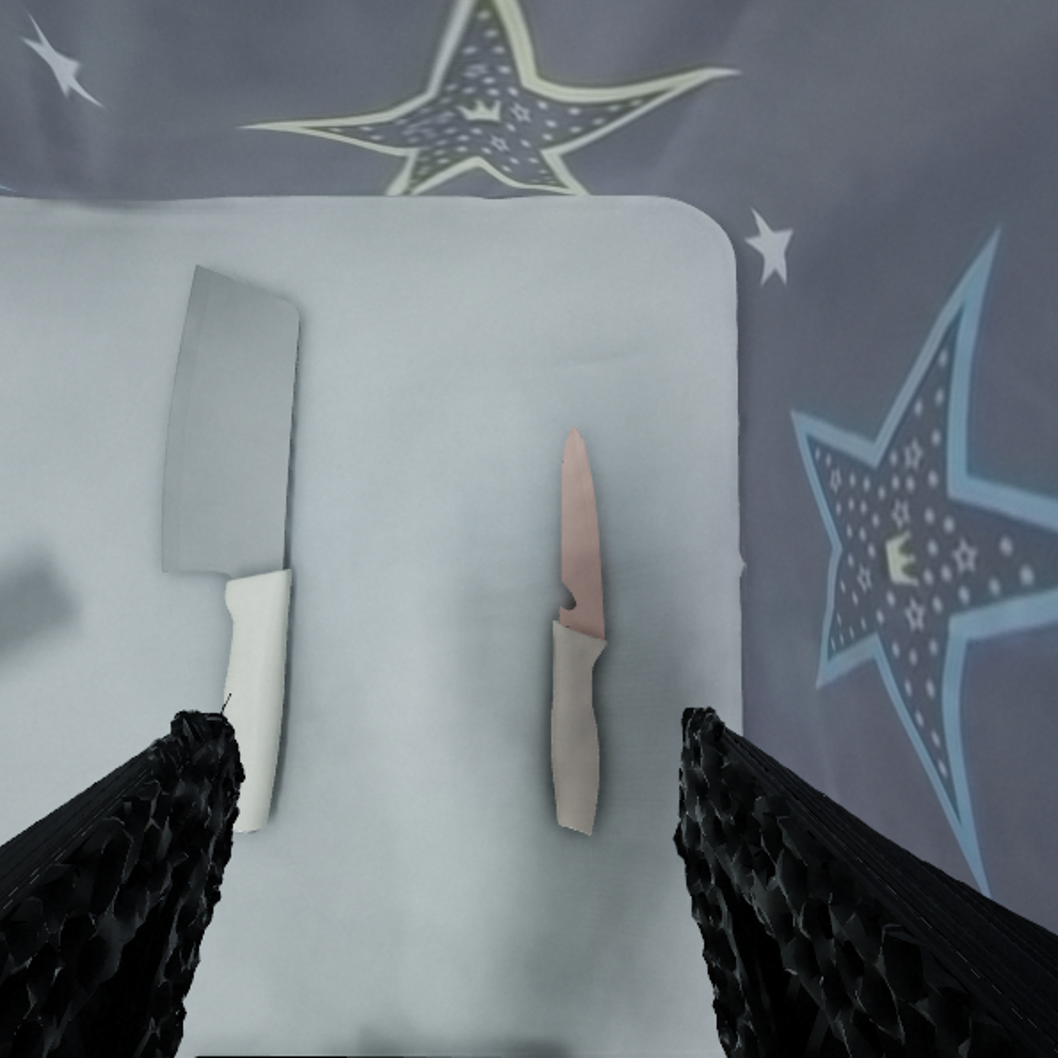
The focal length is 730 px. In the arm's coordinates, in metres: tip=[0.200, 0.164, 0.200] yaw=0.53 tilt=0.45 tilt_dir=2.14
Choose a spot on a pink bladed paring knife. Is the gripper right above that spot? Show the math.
Pink bladed paring knife: pixel (575, 644)
Going straight down, the gripper lands at: (468, 572)
Offset right in the image ~ 0.055 m
Offset up in the image ~ -0.035 m
Image right, in the arm's axes = (cos(yaw), sin(yaw)) = (cos(0.53), sin(0.53)) = (0.863, 0.506)
Image up, in the arm's axes = (-sin(yaw), cos(yaw)) = (-0.506, 0.863)
Move = offset right * image right + offset up * image up = 0.055 * (0.863, 0.506) + (-0.035) * (-0.506, 0.863) = (0.065, -0.002) m
New position = tip + move = (0.200, 0.164) + (0.065, -0.002) = (0.265, 0.162) m
Length of the move = sqrt(0.065**2 + (-0.002)**2) = 0.065 m
Lined up (within 0.02 m)? 0.065 >= 0.02, so no
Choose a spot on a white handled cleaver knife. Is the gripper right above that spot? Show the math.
White handled cleaver knife: pixel (228, 427)
Going straight down, the gripper lands at: (468, 572)
Offset right in the image ~ -0.123 m
Offset up in the image ~ 0.072 m
Image right, in the arm's axes = (cos(yaw), sin(yaw)) = (cos(0.53), sin(0.53)) = (0.863, 0.506)
Image up, in the arm's axes = (-sin(yaw), cos(yaw)) = (-0.506, 0.863)
Move = offset right * image right + offset up * image up = -0.123 * (0.863, 0.506) + 0.072 * (-0.506, 0.863) = (-0.143, 0.000) m
New position = tip + move = (0.200, 0.164) + (-0.143, 0.000) = (0.057, 0.164) m
Length of the move = sqrt((-0.143)**2 + 0.000**2) = 0.143 m
Lined up (within 0.02 m)? 0.143 >= 0.02, so no
